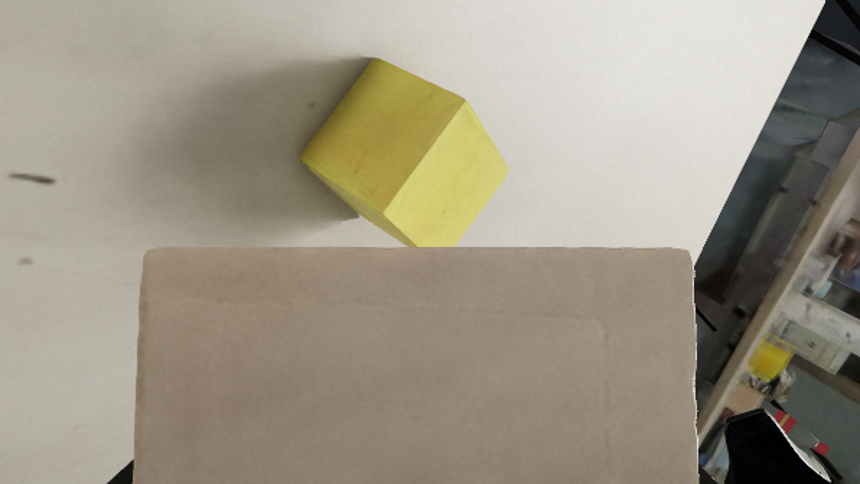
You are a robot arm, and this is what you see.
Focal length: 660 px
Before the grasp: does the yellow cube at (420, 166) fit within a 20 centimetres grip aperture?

yes

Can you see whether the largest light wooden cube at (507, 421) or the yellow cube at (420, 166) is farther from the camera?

the yellow cube

